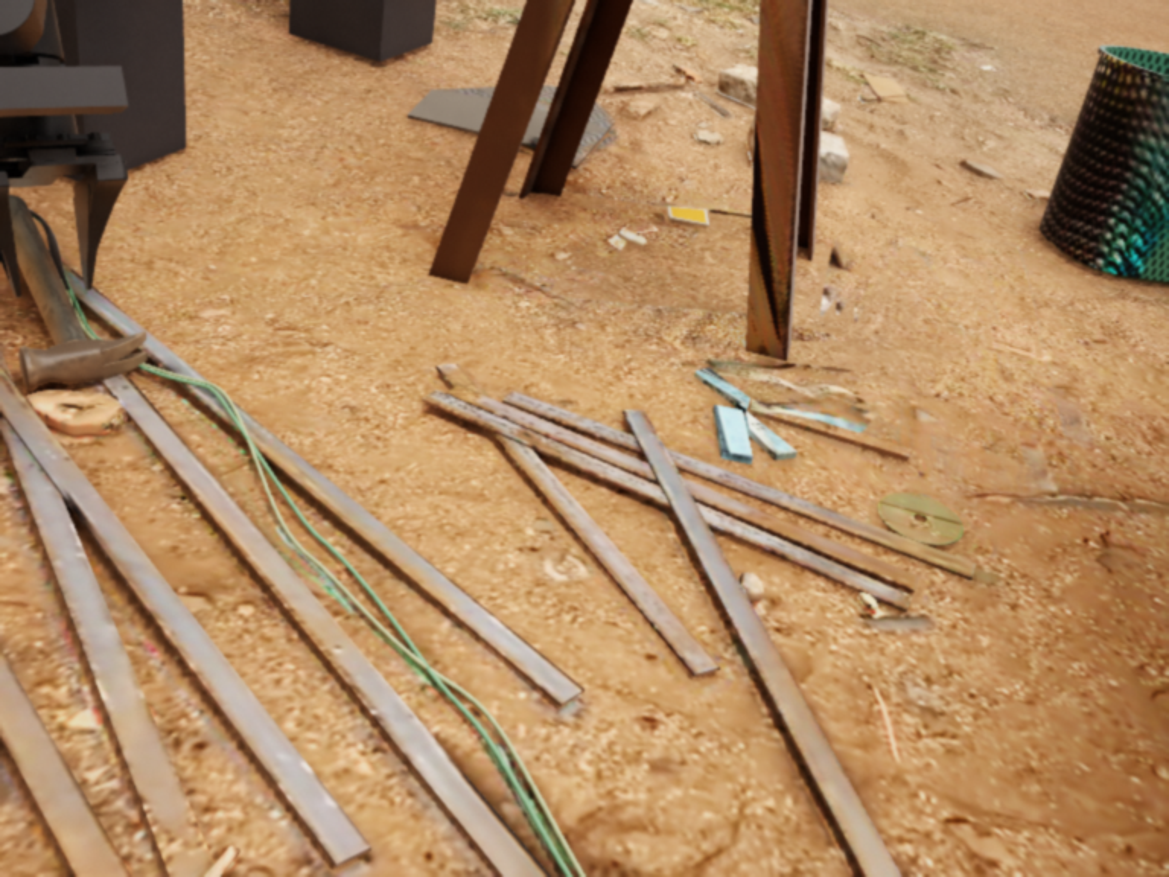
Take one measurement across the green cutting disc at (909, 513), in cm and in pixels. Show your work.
True size ~ 6.3 cm
Opposite edges: (878, 502), (962, 534)
Size in pixels = sqrt((962 - 878)**2 + (534 - 502)**2) = 90 px
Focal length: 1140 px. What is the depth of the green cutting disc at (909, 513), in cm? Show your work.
Distance = focal length * true size / size in pixels = 1140 * 6.3 / 90 = 79.8 cm
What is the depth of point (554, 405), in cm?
90.0
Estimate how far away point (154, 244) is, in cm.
101.7
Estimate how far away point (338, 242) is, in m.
1.087
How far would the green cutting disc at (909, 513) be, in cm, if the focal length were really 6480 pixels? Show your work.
Distance = focal length * true size / size in pixels = 6480 * 6.3 / 90 = 453.6 cm
